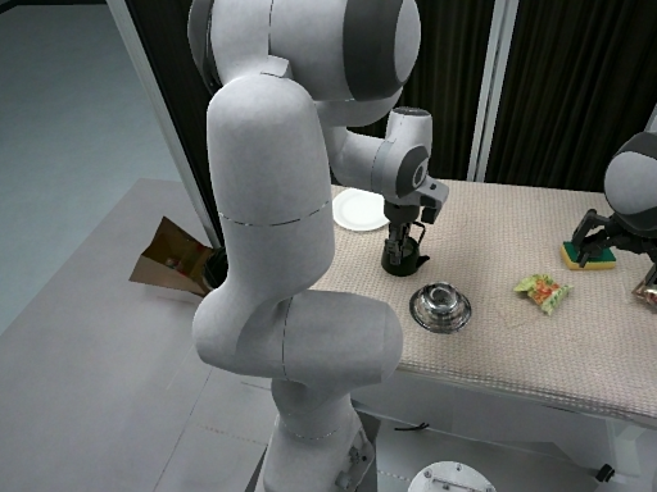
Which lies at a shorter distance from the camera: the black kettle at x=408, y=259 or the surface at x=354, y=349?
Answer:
the surface at x=354, y=349
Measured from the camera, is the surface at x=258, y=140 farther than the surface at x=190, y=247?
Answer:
no
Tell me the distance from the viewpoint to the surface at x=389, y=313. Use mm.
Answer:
492 millimetres
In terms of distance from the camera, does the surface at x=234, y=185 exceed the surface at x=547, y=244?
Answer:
no
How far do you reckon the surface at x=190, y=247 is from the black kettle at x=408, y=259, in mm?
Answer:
1337 millimetres
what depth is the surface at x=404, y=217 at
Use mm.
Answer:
879 millimetres
